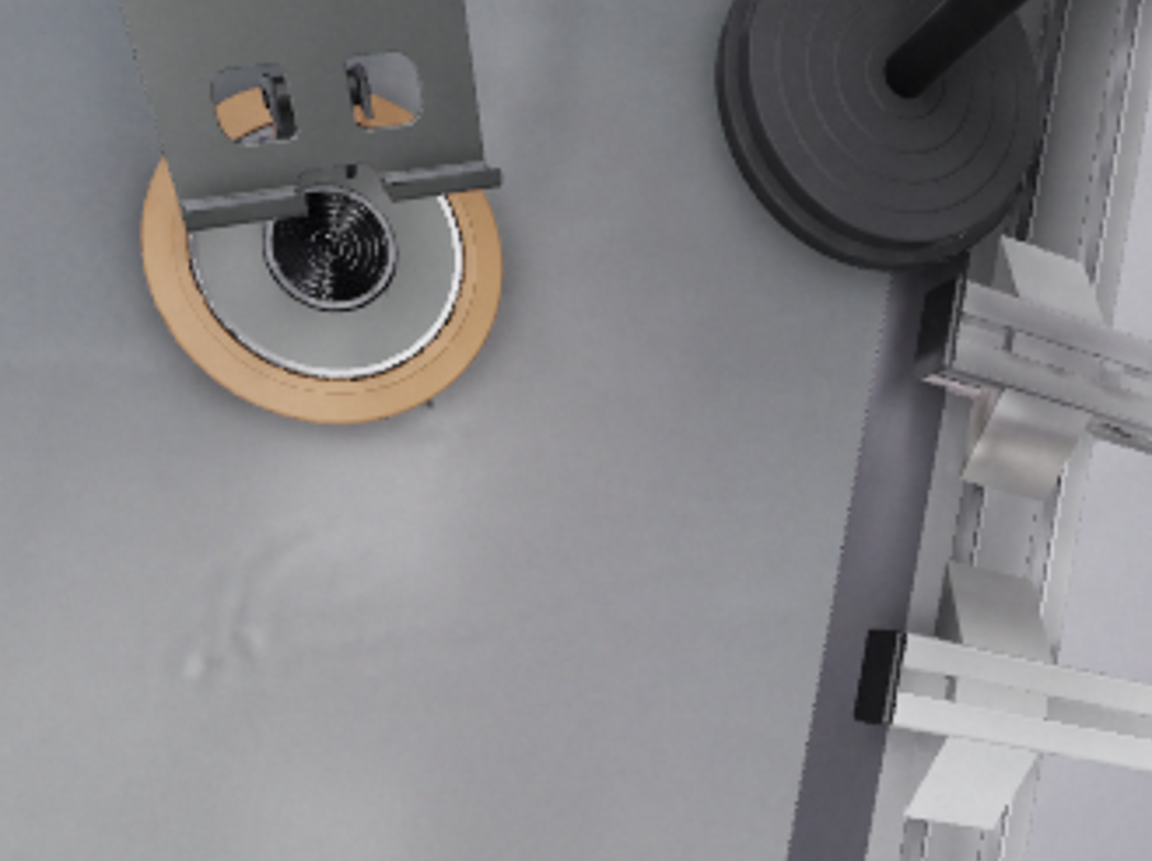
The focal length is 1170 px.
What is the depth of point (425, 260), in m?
0.331
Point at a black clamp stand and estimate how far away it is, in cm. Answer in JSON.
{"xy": [817, 113], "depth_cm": 36.1}
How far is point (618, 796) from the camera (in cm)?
35.8
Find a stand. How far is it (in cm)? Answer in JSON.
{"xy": [358, 257], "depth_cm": 32.4}
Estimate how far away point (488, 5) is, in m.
0.348
